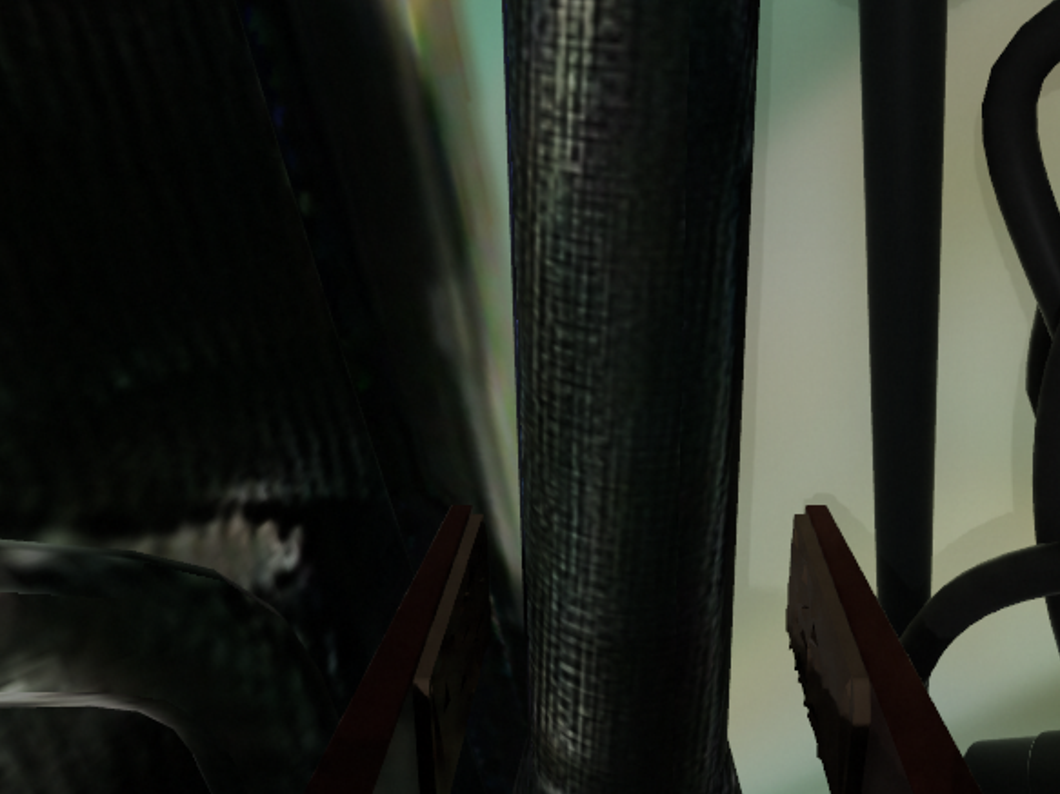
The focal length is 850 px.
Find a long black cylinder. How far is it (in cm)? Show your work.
Pixel: (600, 420)
Edges: (512, 303), (747, 303)
Span in pixels = 747 - 512 = 235 px
Physical span ~ 3.4 cm
Distance = focal length * physical span / span in pixels = 850 * 3.4 / 235 = 12.3 cm
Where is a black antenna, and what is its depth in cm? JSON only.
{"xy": [908, 380], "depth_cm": 12.4}
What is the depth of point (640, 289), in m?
0.11
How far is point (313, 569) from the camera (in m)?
0.15
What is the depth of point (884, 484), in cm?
13.3
